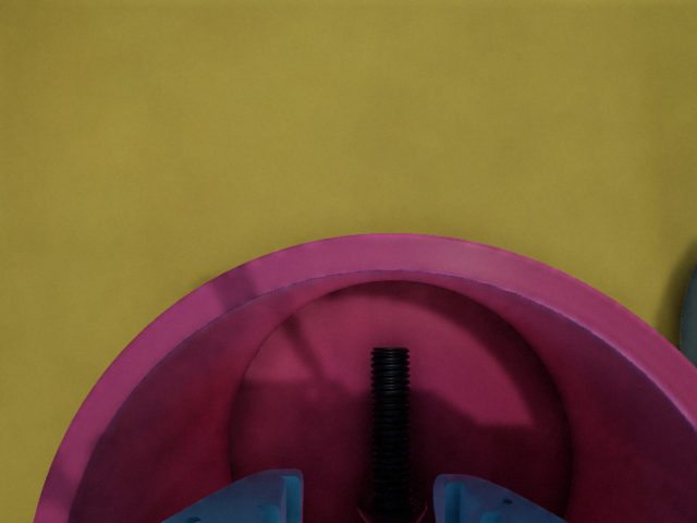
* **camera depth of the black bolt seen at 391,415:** 0.093 m
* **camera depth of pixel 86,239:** 0.116 m
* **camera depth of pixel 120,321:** 0.114 m
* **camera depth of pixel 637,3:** 0.106 m
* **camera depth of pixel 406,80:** 0.110 m
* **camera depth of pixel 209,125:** 0.115 m
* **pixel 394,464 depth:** 0.091 m
